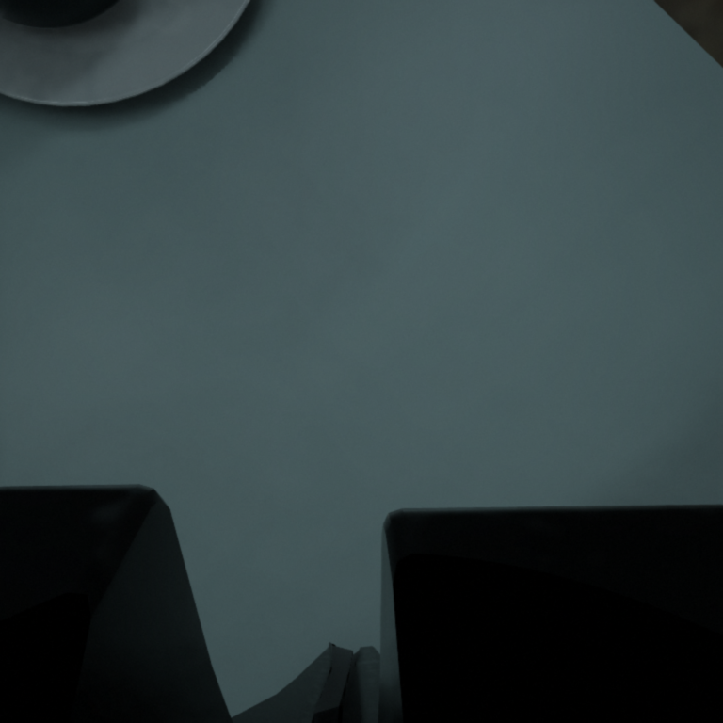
Q: Please report the distance between the lens and the point at (86, 113).
A: 0.223 meters.
Q: Report the depth value at the point at (16, 383).
A: 0.213 meters.
Q: From the viewpoint of this shot, is the point at (24, 345) under 0.35 meters away? Write 1 for yes and 0 for no.
A: 1
Q: What's the depth of the point at (367, 274) in this frame?
A: 0.216 meters.
Q: please estimate depth for the point at (361, 458)
A: 0.210 meters.
Q: hey which is further back, the point at (284, 715) or the point at (560, 131)
A: The point at (560, 131).
Q: Estimate, in the real 3D scene, the distance from the point at (367, 274) to the point at (24, 345).
A: 0.121 meters.
